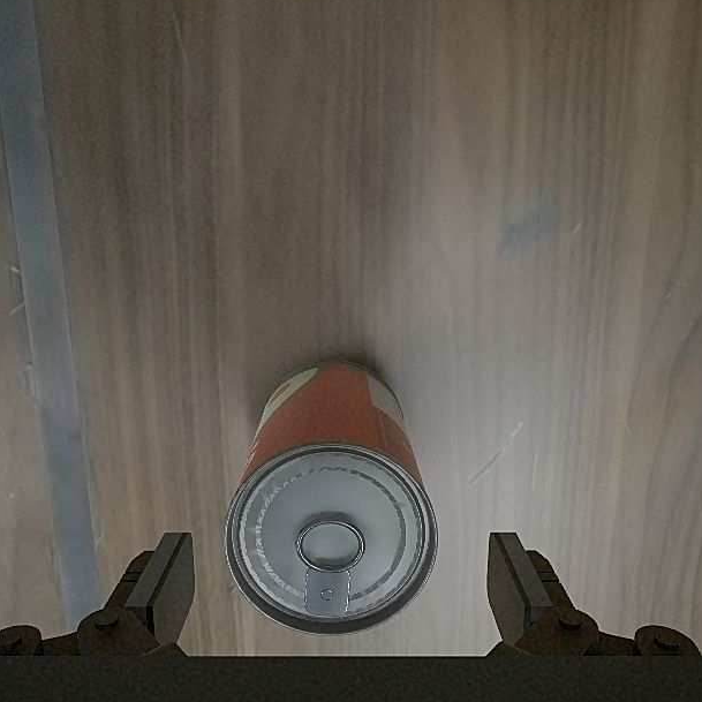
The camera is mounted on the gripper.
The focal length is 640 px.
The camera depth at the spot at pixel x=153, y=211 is 0.27 metres.
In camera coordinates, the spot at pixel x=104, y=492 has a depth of 0.30 metres.
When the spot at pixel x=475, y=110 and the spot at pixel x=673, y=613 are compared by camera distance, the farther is the spot at pixel x=673, y=613.
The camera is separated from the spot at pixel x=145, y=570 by 0.16 metres.
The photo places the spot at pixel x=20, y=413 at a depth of 0.29 metres.
